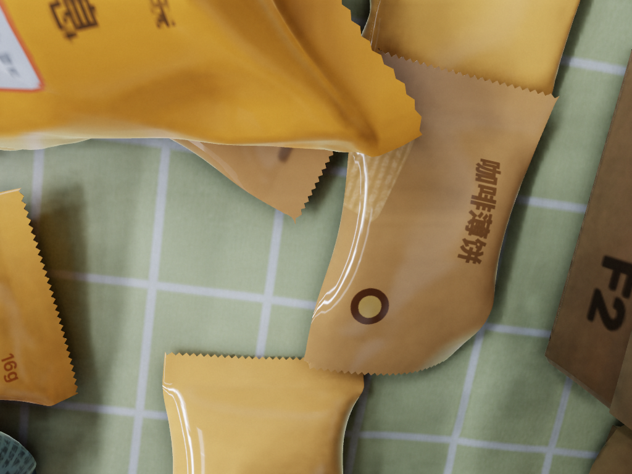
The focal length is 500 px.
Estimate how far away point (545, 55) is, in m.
0.155
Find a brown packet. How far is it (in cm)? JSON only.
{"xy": [415, 250], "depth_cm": 15.5}
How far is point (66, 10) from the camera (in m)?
0.073
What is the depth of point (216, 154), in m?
0.154
